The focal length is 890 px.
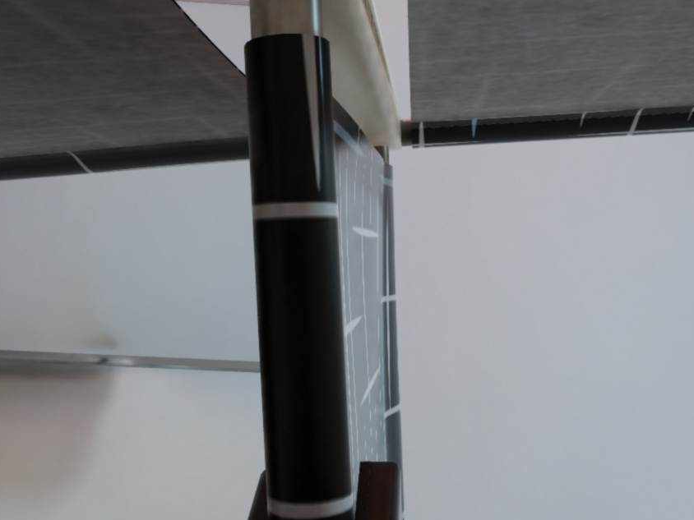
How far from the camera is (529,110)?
0.331 metres

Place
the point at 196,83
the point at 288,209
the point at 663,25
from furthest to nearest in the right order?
the point at 196,83 > the point at 663,25 > the point at 288,209

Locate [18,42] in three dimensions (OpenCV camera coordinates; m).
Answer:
(-0.072, -0.048, 0.197)

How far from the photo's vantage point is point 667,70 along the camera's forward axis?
0.908 ft

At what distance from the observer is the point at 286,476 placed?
13.2 cm

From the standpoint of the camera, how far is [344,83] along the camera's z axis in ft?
0.688

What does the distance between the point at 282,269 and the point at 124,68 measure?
0.116 m

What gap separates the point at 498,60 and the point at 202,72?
84 mm

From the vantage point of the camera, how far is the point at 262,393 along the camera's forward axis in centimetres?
13.6

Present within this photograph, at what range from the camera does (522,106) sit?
12.74 inches

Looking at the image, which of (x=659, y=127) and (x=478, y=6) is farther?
(x=659, y=127)

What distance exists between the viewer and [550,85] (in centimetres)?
29.1

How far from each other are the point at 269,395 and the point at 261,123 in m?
0.040

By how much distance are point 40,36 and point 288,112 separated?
0.293 ft

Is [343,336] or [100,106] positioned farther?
[100,106]

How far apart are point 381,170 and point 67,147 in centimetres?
12.6

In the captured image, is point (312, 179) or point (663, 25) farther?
point (663, 25)

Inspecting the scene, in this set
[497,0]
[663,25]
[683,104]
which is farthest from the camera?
[683,104]

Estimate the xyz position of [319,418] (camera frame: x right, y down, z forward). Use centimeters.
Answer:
(-0.4, 2.3, 13.1)

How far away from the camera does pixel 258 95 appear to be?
0.132 m

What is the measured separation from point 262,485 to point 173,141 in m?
0.222

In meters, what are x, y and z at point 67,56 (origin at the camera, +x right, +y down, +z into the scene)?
(-0.066, -0.048, 0.211)

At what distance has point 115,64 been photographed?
22.0 centimetres
